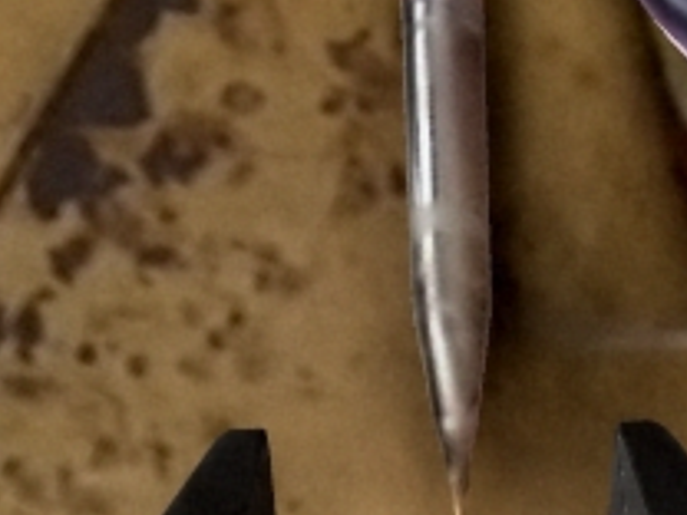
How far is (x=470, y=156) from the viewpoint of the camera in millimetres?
142

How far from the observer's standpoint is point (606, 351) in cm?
14.7

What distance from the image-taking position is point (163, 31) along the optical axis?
152mm

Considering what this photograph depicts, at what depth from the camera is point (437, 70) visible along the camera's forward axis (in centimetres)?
14.4

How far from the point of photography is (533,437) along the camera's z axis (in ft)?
0.474

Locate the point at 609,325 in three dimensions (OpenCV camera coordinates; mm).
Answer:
(26, 6, 148)

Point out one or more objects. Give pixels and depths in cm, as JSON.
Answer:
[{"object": "pen", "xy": [440, 252], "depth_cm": 14.0}]

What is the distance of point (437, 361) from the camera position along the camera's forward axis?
0.454 ft

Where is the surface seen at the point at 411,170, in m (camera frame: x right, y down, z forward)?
(0.006, -0.008, 0.144)

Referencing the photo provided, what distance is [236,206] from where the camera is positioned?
148 mm

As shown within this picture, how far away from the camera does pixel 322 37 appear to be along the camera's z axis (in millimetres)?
153

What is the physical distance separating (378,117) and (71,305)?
0.114 feet
